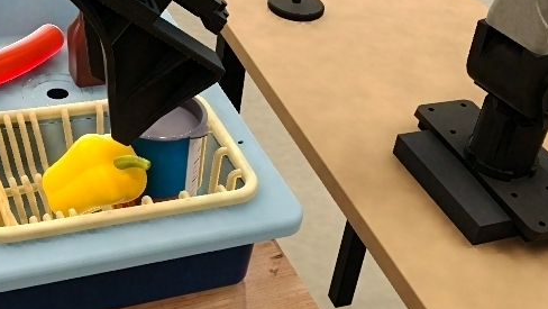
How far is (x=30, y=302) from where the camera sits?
1.739 ft

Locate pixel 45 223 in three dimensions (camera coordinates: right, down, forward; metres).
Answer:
(-0.135, 0.041, 0.502)

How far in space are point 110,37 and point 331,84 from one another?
1.706 ft

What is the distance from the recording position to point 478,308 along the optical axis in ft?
2.197

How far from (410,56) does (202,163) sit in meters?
0.449

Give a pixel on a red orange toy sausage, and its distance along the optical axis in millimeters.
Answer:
[18,61], 724 millimeters

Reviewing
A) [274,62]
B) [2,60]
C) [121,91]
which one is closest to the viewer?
[121,91]

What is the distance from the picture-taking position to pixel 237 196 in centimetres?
55.0

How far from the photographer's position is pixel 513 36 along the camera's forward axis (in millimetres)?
678

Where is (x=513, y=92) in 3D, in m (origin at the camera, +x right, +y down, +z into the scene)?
(0.197, -0.051, 0.691)

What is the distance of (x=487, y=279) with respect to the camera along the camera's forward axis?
0.700 m

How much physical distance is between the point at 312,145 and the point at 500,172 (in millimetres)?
181

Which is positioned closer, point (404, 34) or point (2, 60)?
point (2, 60)

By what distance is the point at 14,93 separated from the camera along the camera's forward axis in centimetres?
72.1

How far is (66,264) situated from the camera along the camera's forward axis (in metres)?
0.491

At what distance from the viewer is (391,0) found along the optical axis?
1125 mm

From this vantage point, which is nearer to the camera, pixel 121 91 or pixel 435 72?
pixel 121 91

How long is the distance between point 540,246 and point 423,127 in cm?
17.0
